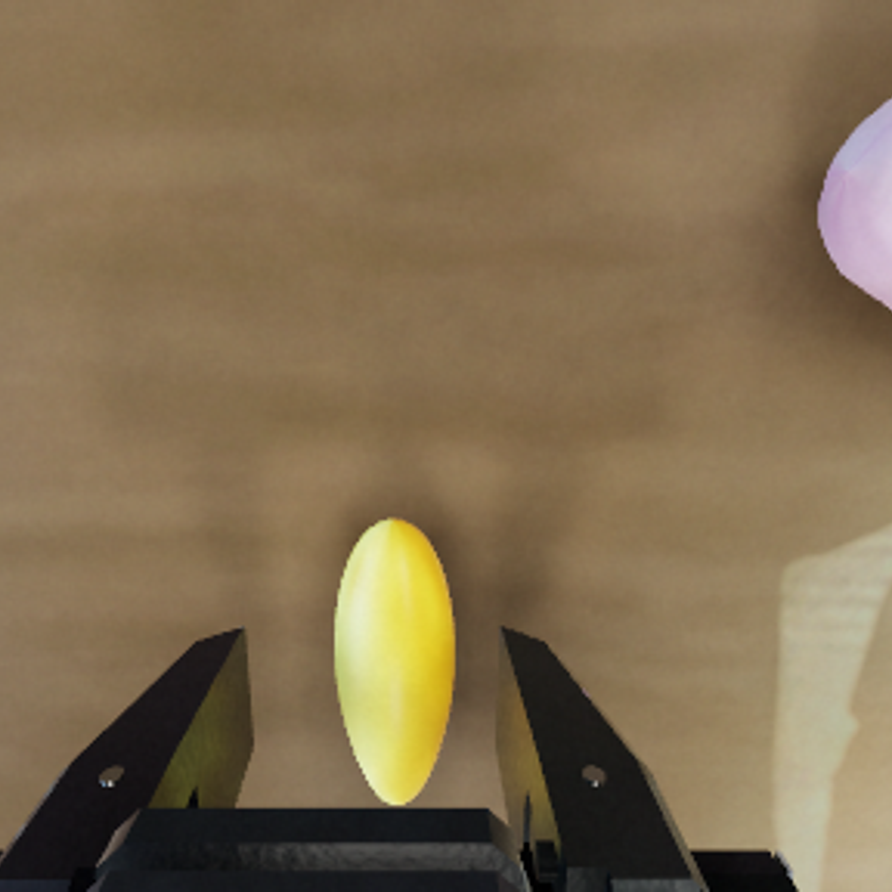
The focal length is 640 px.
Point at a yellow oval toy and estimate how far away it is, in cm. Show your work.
Location: (410, 670)
Edge pixels: (335, 662), (454, 662)
Size in the image = 454 - 335 = 119 px
True size ≈ 2.1 cm
Depth = focal length · true size / size in the image = 640 · 2.1 / 119 = 11.3 cm
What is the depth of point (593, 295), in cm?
11.4
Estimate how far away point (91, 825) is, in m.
0.069
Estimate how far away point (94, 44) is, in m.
0.104
